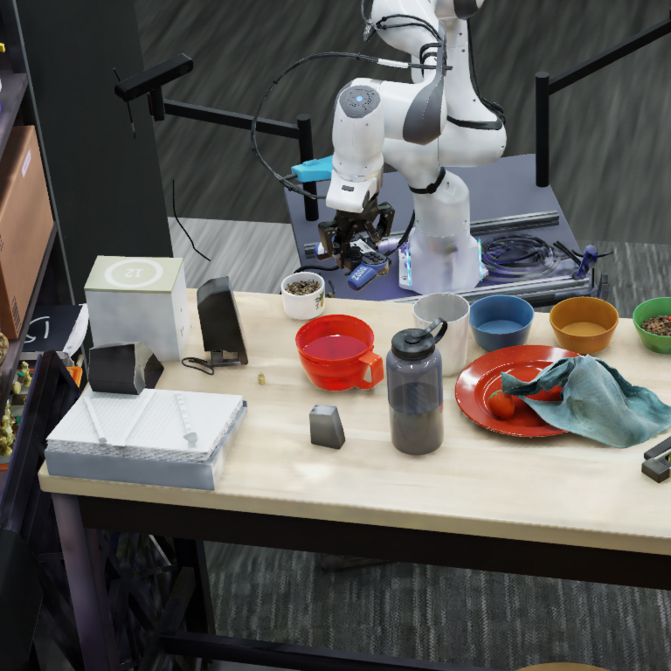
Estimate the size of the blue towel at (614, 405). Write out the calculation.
Actual size ≈ 23.4 cm
Edge pixels: (535, 377), (670, 426)
Size in pixels = sqrt((670 - 535)^2 + (426 - 377)^2) = 144 px
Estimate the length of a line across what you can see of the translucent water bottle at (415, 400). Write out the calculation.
Actual size ≈ 8.9 cm
Edge pixels: (388, 402), (442, 400)
Size in pixels = sqrt((442 - 388)^2 + (402 - 400)^2) = 54 px
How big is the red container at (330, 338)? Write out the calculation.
Actual size ≈ 13.0 cm
Edge pixels: (300, 362), (373, 346)
Size in pixels = sqrt((373 - 300)^2 + (362 - 346)^2) = 75 px
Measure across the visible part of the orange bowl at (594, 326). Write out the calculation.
Actual size ≈ 11.2 cm
Edge pixels: (551, 325), (616, 325)
Size in pixels = 616 - 551 = 65 px
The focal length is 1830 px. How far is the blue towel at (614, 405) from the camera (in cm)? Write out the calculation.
Depth = focal length * actual size / size in pixels = 1830 * 23.4 / 144 = 297.4 cm
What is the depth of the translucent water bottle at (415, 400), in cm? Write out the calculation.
Depth = focal length * actual size / size in pixels = 1830 * 8.9 / 54 = 301.6 cm
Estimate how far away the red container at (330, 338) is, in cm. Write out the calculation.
Depth = focal length * actual size / size in pixels = 1830 * 13.0 / 75 = 317.2 cm
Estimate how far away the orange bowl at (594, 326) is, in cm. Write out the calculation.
Depth = focal length * actual size / size in pixels = 1830 * 11.2 / 65 = 315.3 cm
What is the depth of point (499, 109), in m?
3.63
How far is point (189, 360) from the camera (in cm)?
330.0
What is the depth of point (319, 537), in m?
3.00
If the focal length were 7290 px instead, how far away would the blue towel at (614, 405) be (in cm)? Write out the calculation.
Depth = focal length * actual size / size in pixels = 7290 * 23.4 / 144 = 1184.6 cm
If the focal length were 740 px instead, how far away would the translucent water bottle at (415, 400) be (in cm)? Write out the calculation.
Depth = focal length * actual size / size in pixels = 740 * 8.9 / 54 = 122.0 cm
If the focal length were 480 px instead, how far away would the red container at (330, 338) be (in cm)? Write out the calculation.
Depth = focal length * actual size / size in pixels = 480 * 13.0 / 75 = 83.2 cm
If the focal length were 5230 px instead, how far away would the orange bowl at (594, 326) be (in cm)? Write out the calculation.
Depth = focal length * actual size / size in pixels = 5230 * 11.2 / 65 = 901.2 cm
